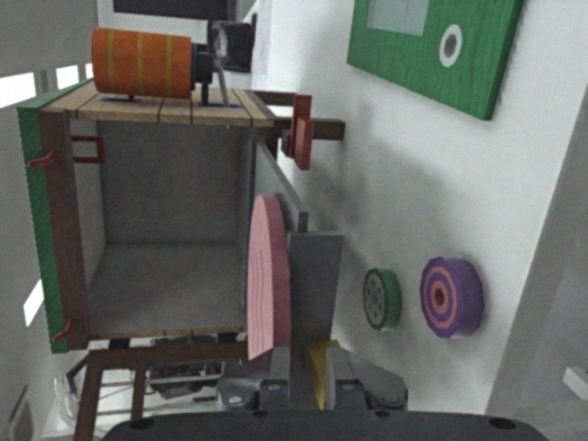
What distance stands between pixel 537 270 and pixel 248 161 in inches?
9.27

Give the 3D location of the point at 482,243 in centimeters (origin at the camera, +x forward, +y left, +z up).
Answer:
(18.3, -7.6, -0.9)

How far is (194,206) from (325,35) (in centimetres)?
23.7

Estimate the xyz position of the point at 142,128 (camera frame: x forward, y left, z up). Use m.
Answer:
(0.475, 0.157, 0.096)

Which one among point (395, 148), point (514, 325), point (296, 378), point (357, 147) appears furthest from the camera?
point (357, 147)

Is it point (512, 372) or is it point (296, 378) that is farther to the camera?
point (296, 378)

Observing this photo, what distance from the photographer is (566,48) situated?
142mm

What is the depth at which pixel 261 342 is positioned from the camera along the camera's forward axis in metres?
0.239

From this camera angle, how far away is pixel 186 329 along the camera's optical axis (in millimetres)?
383

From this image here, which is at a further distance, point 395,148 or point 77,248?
point 77,248

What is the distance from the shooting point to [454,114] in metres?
0.203

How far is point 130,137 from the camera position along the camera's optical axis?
476 millimetres

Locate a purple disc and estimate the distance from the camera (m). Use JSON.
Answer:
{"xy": [454, 279], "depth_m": 0.184}

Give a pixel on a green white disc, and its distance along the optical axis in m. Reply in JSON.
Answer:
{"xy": [390, 291], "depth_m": 0.251}

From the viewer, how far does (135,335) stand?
0.375 meters

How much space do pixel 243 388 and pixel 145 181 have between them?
1.307ft

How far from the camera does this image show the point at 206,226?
0.531 m

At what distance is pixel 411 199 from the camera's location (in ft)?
0.796

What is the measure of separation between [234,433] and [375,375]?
7.7 cm

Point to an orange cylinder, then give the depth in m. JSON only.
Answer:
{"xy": [129, 72], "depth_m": 0.327}
